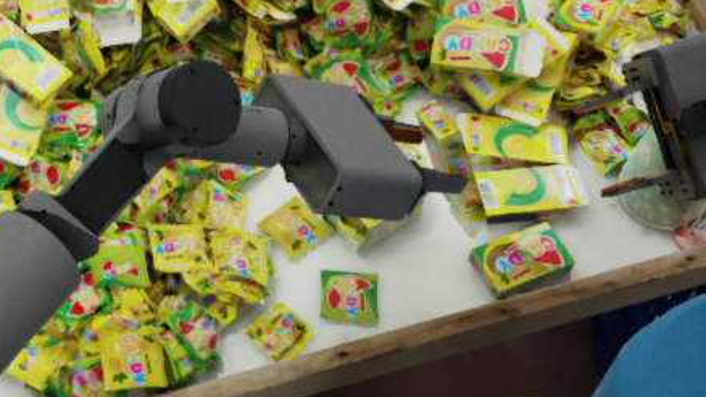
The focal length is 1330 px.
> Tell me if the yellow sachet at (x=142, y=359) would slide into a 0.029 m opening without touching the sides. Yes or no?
No.
